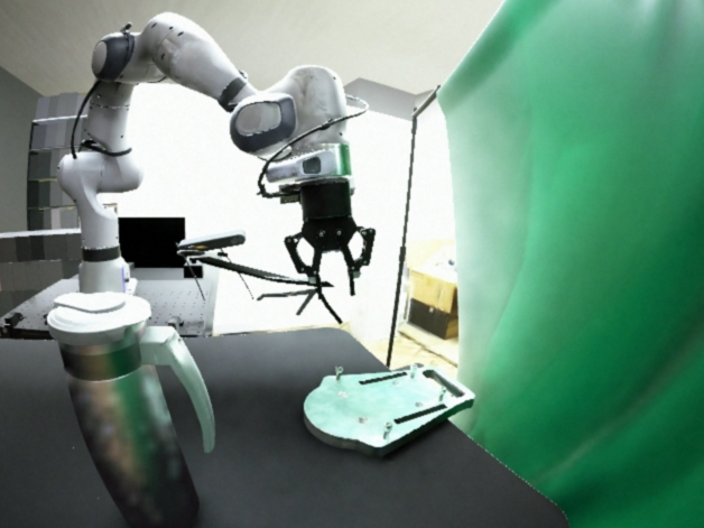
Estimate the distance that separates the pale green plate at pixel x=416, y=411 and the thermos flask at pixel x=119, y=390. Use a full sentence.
The distance separating the pale green plate at pixel x=416, y=411 and the thermos flask at pixel x=119, y=390 is roughly 0.397 m.
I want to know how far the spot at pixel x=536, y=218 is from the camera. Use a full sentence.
The scene depth at the spot at pixel x=536, y=218 is 0.413 m.
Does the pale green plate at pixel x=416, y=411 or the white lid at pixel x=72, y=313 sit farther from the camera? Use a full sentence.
Of the pale green plate at pixel x=416, y=411 and the white lid at pixel x=72, y=313, the one with the larger depth is the pale green plate.
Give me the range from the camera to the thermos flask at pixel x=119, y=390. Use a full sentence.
Seen from the camera, the thermos flask at pixel x=119, y=390 lies at a depth of 0.170 m.
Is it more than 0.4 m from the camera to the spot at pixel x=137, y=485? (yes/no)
No
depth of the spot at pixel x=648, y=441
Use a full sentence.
In this image, the depth of the spot at pixel x=648, y=441 is roughly 0.158 m.
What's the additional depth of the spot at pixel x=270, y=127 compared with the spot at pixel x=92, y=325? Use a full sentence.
The offset in depth of the spot at pixel x=270, y=127 relative to the spot at pixel x=92, y=325 is 0.243 m.
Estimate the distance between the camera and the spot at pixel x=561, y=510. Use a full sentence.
The spot at pixel x=561, y=510 appears at a camera distance of 0.242 m.
